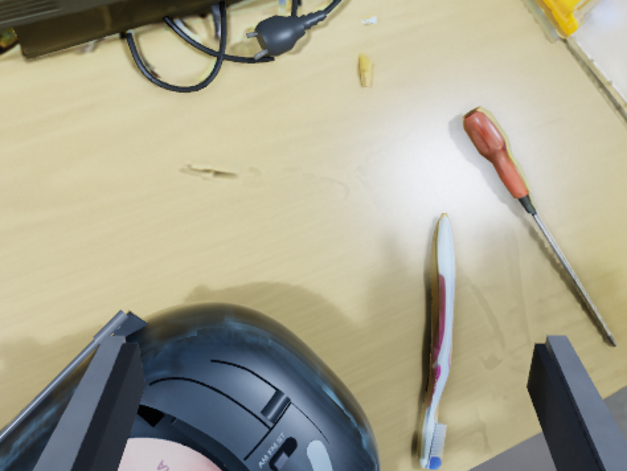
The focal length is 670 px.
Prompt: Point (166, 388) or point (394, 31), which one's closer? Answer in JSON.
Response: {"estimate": "point (166, 388)"}

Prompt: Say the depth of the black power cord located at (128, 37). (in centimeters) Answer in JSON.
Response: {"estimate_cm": 45.9}

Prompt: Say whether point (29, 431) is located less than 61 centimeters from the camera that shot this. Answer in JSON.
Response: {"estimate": true}

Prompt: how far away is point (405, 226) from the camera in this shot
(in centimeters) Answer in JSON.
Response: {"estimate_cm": 51.5}

